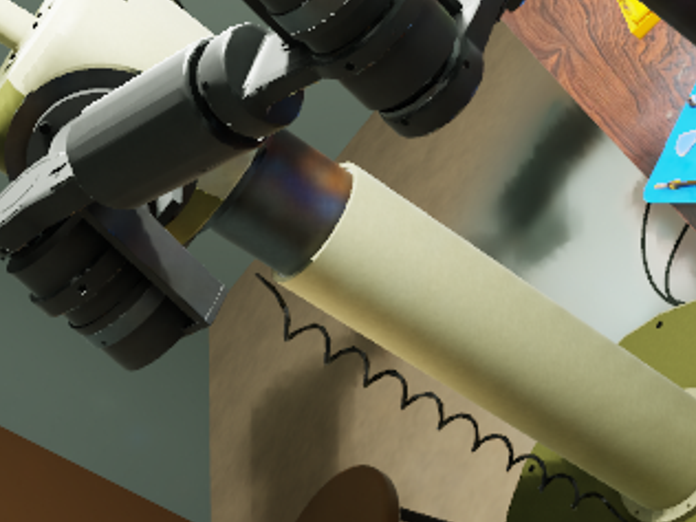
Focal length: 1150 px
does point [415, 459] sit closer to the lens than point [633, 461] does
Options: No | Yes
=> No
I need the depth offset of point [423, 481] relative to point [3, 153], please.
Options: 1.16 m | 0.82 m | 1.62 m
=> 1.62 m
Please identify which of point [648, 494] and point [582, 300] is nearest the camera.
Options: point [648, 494] | point [582, 300]
=> point [648, 494]
Please compute the straight-line distance between point [582, 300] and point [648, 494].
Options: 0.69 m | 1.11 m
=> 1.11 m
What is the true 3D distance from point [633, 461] to point [410, 126]?
Options: 0.62 m | 0.89 m
=> 0.89 m
